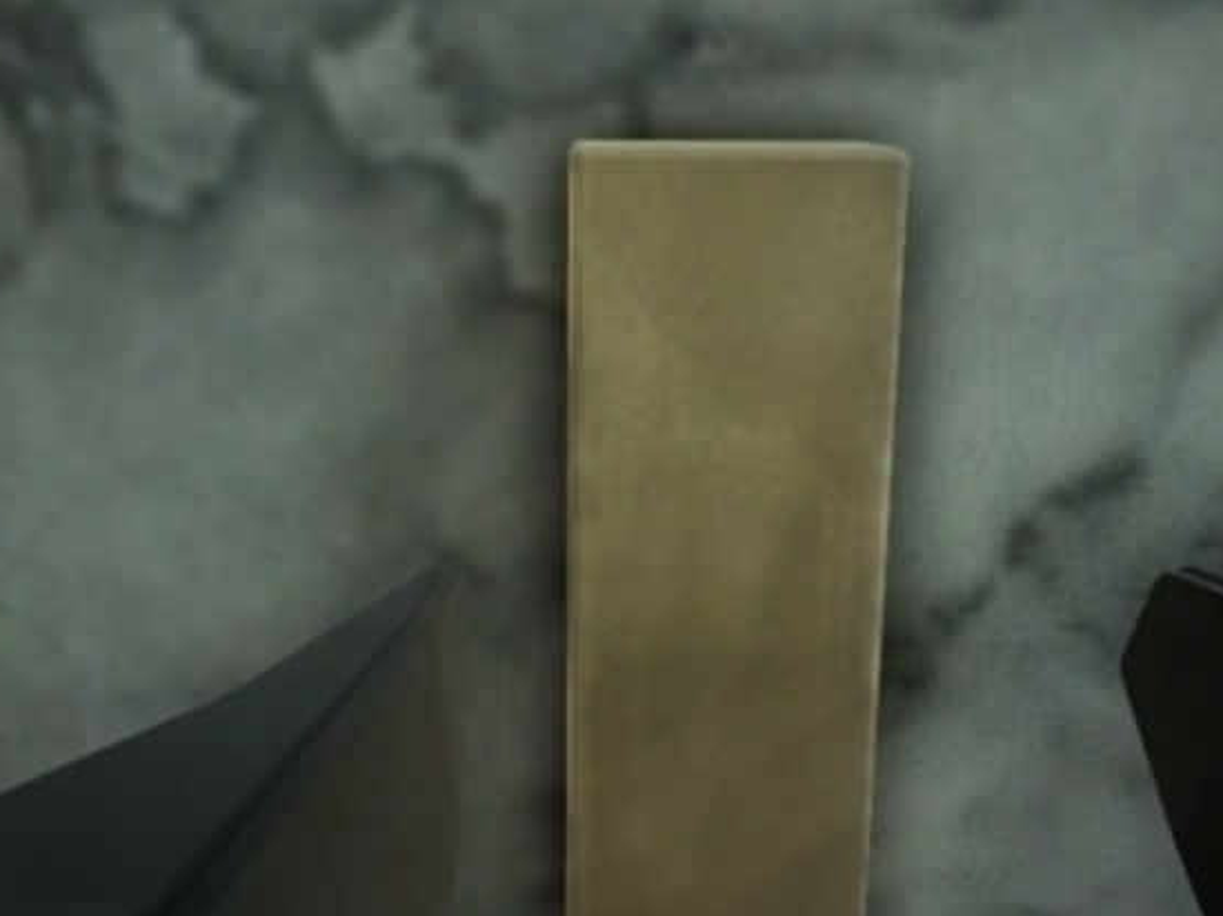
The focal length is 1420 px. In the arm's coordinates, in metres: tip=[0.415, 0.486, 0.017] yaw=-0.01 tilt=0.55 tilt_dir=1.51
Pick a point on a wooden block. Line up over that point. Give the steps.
Wooden block: at (774, 510)
Going straight down, the gripper lands at: (780, 565)
Gap right in the picture ≈ -0.001 m
Gap up in the picture ≈ 0.004 m
Picture right, in the arm's axes = (cos(yaw), sin(yaw)) = (cos(-0.01), sin(-0.01)) = (1.000, -0.010)
Picture up, in the arm's axes = (-sin(yaw), cos(yaw)) = (0.010, 1.000)
Move = gap right × picture right + gap up × picture up = -0.001 × (1.000, -0.010) + 0.004 × (0.010, 1.000) = (-0.001, 0.004) m
Target = tip + move = (0.415, 0.486) + (-0.001, 0.004) = (0.414, 0.490) m
Distance to move = √((-0.001)² + 0.004²) = 0.004 m
Lined up before moving (within 0.02 m)? 0.004 < 0.02, so yes
